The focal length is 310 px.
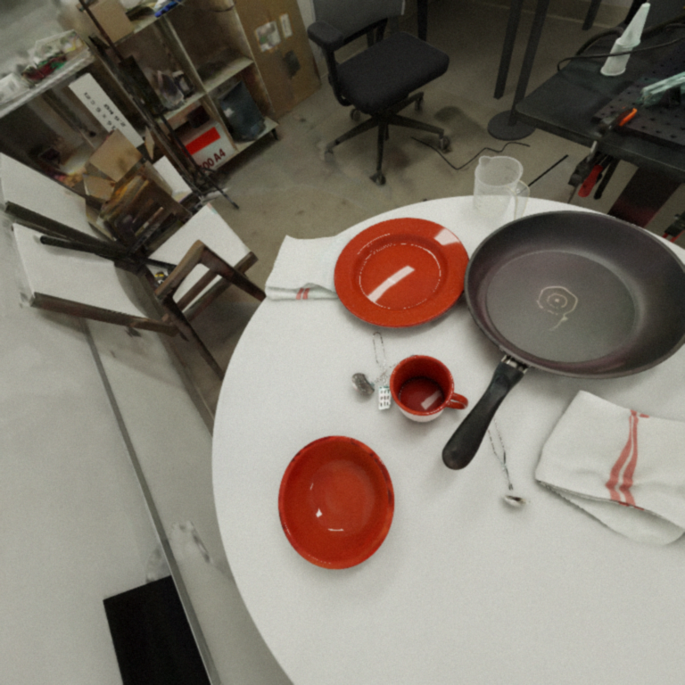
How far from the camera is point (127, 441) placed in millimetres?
810

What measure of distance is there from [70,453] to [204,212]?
3.504 ft

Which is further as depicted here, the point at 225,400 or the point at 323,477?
the point at 225,400

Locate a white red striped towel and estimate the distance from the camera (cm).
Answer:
(644, 502), 37.6 cm

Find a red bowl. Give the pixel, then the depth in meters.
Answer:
(321,499), 0.487 meters

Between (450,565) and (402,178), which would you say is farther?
(402,178)

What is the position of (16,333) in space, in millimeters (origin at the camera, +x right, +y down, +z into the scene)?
(-791, -23, 754)

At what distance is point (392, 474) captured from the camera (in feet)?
1.589

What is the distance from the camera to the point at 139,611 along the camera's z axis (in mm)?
536

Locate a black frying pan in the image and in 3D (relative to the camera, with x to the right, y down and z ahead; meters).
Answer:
(607,303), at (0.442, -0.065, 0.517)

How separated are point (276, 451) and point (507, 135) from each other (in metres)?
2.074

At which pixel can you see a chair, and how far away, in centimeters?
(95, 282), 110.1 centimeters

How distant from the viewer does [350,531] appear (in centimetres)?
45.8

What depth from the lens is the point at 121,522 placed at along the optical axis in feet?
2.077

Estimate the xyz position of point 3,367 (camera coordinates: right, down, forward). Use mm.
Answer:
(-713, 53, 653)

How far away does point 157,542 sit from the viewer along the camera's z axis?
26.44 inches

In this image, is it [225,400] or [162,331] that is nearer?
[225,400]

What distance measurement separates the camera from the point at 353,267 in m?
0.643

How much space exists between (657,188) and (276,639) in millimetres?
1064

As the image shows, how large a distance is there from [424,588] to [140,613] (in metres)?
0.492

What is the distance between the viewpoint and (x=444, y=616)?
0.401 m
